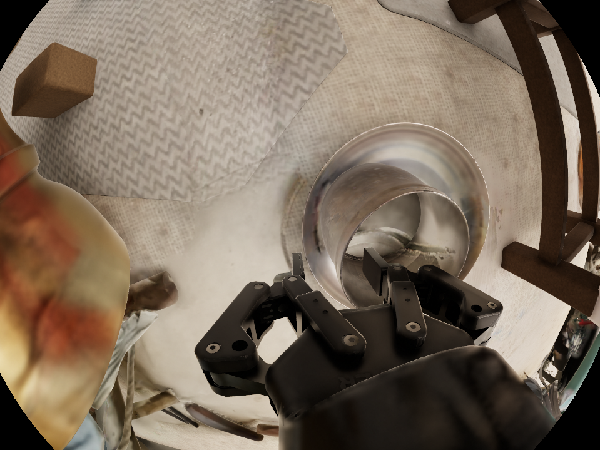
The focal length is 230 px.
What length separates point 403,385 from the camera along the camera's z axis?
0.107 feet

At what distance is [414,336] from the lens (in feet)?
0.219

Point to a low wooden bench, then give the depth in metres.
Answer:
(540, 266), 0.212 metres

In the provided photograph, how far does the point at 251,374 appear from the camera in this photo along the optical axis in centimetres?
6.9

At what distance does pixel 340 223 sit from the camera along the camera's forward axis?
0.181 meters

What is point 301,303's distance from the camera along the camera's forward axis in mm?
95

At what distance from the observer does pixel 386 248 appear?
0.270 metres

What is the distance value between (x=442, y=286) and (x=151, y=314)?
30.5cm

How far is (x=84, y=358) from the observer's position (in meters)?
0.090

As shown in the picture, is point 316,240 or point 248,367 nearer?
point 248,367

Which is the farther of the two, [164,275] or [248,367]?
[164,275]

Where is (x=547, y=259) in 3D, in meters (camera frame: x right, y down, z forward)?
(0.395, 0.056, 0.204)

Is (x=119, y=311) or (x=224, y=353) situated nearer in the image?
(x=224, y=353)

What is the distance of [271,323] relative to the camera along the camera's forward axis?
11.9 centimetres

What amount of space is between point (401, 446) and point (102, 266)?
22.8cm

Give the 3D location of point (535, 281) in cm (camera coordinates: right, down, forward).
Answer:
(39.2, 9.4, 22.3)

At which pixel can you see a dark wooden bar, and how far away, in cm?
(207,415), 37.1 cm

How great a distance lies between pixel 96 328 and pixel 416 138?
0.362m

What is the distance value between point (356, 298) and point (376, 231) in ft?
0.309
